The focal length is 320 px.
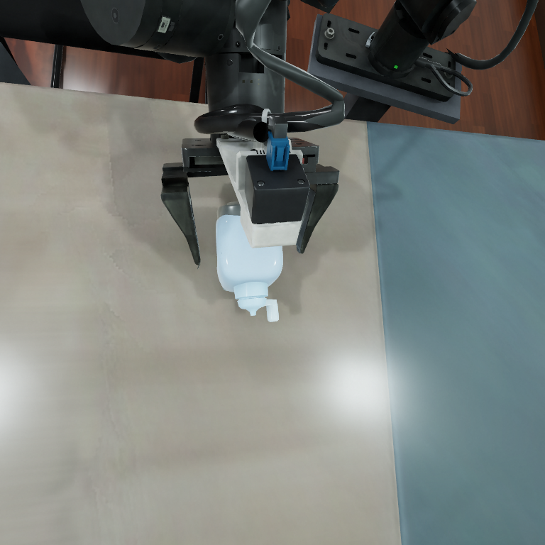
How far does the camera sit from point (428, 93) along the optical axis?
0.441 metres

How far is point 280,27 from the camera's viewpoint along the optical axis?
0.685 feet

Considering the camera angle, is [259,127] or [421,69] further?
[421,69]

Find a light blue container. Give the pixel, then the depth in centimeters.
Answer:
[252,274], 26.7 centimeters

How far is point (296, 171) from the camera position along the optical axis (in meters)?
0.171

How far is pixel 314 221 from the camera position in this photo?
280 mm

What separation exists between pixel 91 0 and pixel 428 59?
448 millimetres

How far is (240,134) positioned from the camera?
0.571 ft

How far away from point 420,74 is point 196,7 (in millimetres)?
392

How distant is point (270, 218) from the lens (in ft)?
0.578

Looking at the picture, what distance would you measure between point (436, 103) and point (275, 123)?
406mm

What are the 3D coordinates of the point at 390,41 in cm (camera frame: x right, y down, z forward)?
(14.2, -27.8, 38.9)

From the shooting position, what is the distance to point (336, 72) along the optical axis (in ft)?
1.388

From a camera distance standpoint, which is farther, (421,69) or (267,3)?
(421,69)

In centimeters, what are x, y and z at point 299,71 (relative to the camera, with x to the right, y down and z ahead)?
(1.2, -9.1, 14.5)

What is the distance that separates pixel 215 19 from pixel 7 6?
800 mm

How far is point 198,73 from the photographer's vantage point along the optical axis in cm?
82.5

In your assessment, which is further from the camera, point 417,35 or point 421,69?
point 421,69
